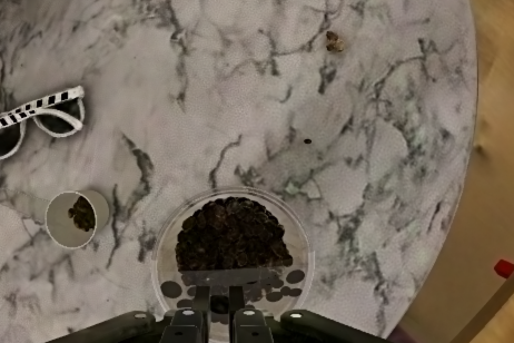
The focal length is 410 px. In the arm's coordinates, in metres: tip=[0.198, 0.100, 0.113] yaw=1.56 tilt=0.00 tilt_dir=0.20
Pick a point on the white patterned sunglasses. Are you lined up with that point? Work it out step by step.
White patterned sunglasses: pixel (1, 144)
Spot straight below the gripper: (221, 283)
Gap right in the image ≈ -0.211 m
Gap up in the image ≈ 0.091 m
Image right, in the arm's axes = (cos(yaw), sin(yaw)) = (cos(1.56), sin(1.56)) = (0.011, 1.000)
Image up, in the arm's axes = (-sin(yaw), cos(yaw)) = (-1.000, 0.011)
Move = gap right * image right + gap up * image up = -0.211 * (0.011, 1.000) + 0.091 * (-1.000, 0.011) = (-0.093, -0.210) m
New position = tip + move = (0.198, 0.100) + (-0.093, -0.210) = (0.105, -0.110) m
Distance to move = sqrt((-0.093)^2 + (-0.210)^2) = 0.230 m
Lined up (within 0.02 m)? 0.230 >= 0.02, so no
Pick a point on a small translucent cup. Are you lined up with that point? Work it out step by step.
Small translucent cup: pixel (59, 217)
Spot straight below the gripper: (221, 283)
Gap right in the image ≈ -0.141 m
Gap up in the image ≈ 0.024 m
Image right, in the arm's axes = (cos(yaw), sin(yaw)) = (cos(1.56), sin(1.56)) = (0.011, 1.000)
Image up, in the arm's axes = (-sin(yaw), cos(yaw)) = (-1.000, 0.011)
Move = gap right * image right + gap up * image up = -0.141 * (0.011, 1.000) + 0.024 * (-1.000, 0.011) = (-0.026, -0.141) m
New position = tip + move = (0.198, 0.100) + (-0.026, -0.141) = (0.172, -0.041) m
Distance to move = sqrt((-0.026)^2 + (-0.141)^2) = 0.143 m
Lined up (within 0.02 m)? 0.143 >= 0.02, so no
